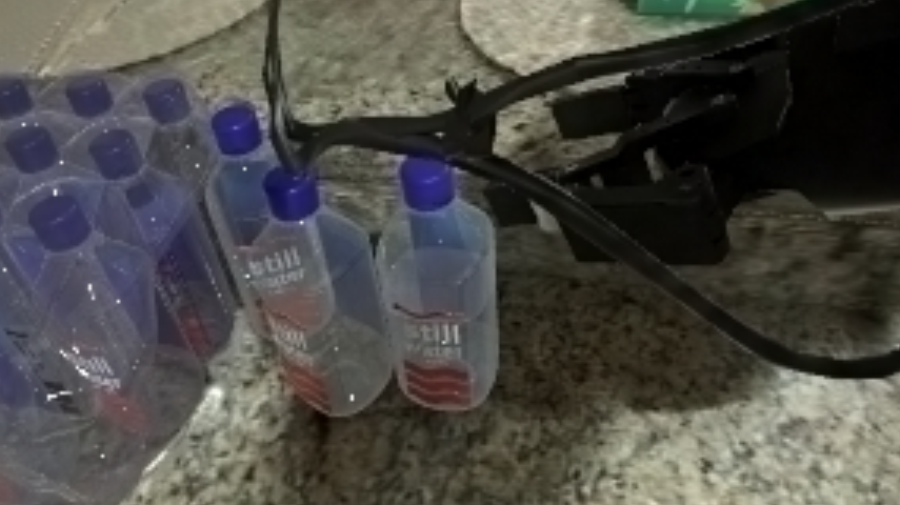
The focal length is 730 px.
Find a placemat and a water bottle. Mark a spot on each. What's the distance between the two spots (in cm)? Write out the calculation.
Placemat: pixel (137, 11), depth ≈ 74.1 cm
Water bottle: pixel (437, 329), depth ≈ 41.9 cm
Offset in the image plane ≈ 40.9 cm
Depth offset = 74.1 - 41.9 = 32.2 cm
Total distance = sqrt(offset in the image plane^2 + depth offset^2) = sqrt(40.9^2 + 32.2^2) = 52.1 cm
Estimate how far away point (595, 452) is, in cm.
44.6
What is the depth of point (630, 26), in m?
0.585
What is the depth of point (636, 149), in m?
0.269
